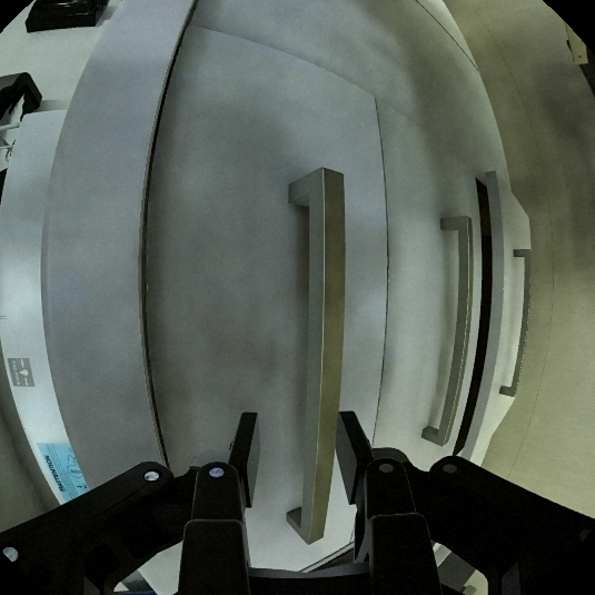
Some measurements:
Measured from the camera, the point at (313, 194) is 11.8 centimetres away.
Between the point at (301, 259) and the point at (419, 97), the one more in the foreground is the point at (301, 259).
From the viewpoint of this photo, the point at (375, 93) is 18.2 centimetres away.
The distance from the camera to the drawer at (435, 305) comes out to 23.2 centimetres.
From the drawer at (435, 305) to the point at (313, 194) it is 17.8 centimetres.
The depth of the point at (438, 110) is 25.2 centimetres.
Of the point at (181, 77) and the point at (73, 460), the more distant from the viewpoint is the point at (73, 460).
